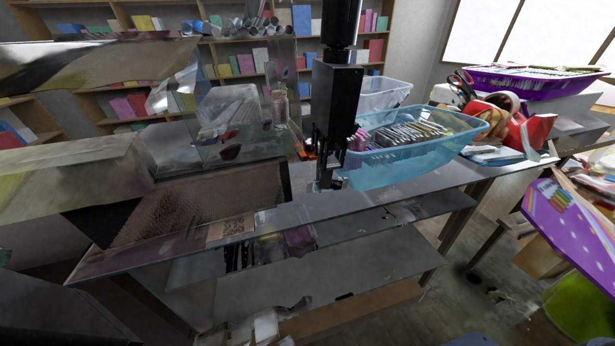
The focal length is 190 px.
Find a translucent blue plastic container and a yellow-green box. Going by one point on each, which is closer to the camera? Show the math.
Translucent blue plastic container: pixel (405, 162), depth ≈ 40.0 cm
Yellow-green box: pixel (99, 161), depth ≈ 24.1 cm
Depths: 24.1 < 40.0
Closer: yellow-green box
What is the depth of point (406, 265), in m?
0.886
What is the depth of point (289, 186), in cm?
38.5
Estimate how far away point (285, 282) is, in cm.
85.2
